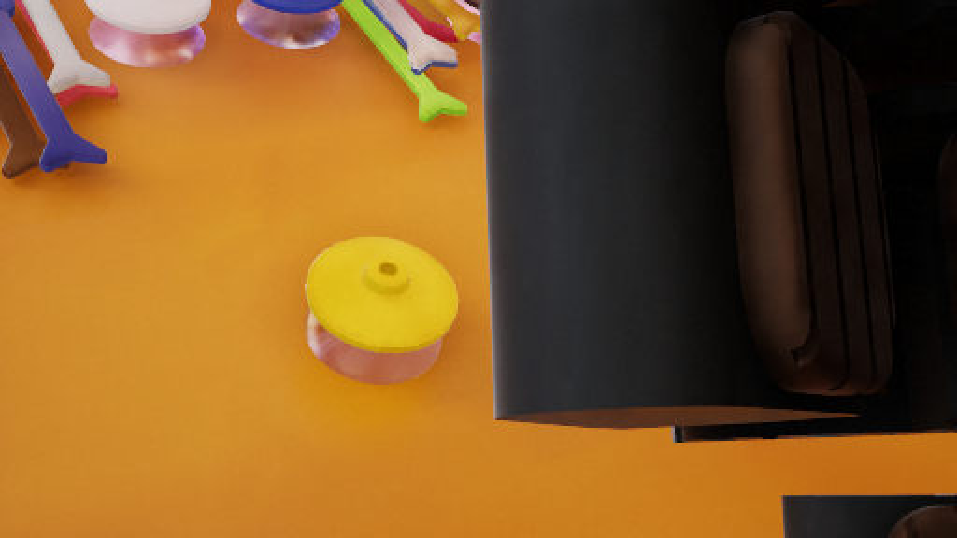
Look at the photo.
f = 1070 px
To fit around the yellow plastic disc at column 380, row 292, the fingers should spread 2.3 cm.
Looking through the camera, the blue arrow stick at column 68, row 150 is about 18.6 cm away.
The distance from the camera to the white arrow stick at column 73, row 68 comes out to 20.2 cm.
